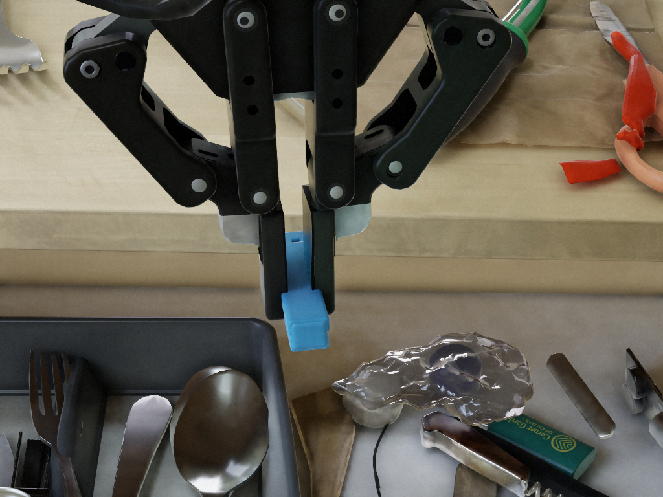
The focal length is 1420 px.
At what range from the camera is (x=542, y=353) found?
2.758 ft

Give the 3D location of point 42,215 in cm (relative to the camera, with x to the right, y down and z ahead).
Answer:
(-12.4, -1.4, 61.0)

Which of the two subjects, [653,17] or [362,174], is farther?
[653,17]

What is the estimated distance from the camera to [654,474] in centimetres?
75.6

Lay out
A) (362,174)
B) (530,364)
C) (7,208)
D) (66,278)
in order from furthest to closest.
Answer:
(66,278)
(530,364)
(7,208)
(362,174)

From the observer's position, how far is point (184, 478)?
2.341ft

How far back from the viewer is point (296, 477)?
0.677 metres

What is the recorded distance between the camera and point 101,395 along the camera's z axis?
0.786 meters

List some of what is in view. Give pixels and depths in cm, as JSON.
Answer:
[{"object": "serving spoon", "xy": [239, 421], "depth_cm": 74.7}, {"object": "brown wooden utensil", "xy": [325, 421], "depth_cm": 77.4}]

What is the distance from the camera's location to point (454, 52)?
0.408 m

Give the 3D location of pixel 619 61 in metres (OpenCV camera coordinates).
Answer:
(0.149, -0.096, 0.733)

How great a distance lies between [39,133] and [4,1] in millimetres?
154

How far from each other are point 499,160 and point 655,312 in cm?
27.0

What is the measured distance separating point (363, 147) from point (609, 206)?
0.723ft

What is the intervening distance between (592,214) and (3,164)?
0.862 ft

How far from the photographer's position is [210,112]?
682 mm

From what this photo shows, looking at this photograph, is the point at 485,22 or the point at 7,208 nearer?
the point at 485,22

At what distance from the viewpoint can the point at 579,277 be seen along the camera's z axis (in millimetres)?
885
